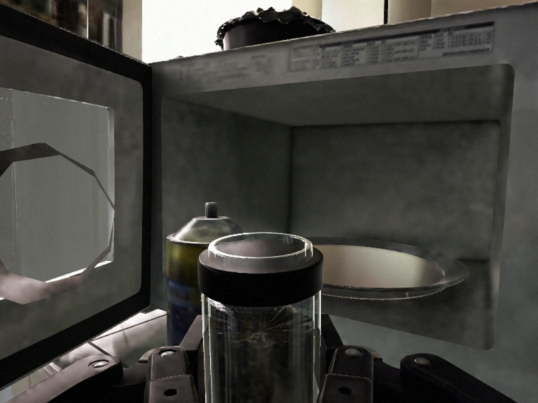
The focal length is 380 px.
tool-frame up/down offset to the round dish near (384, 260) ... down: 0.039 m
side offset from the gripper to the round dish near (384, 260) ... right: 0.160 m
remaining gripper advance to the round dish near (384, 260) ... 0.358 m
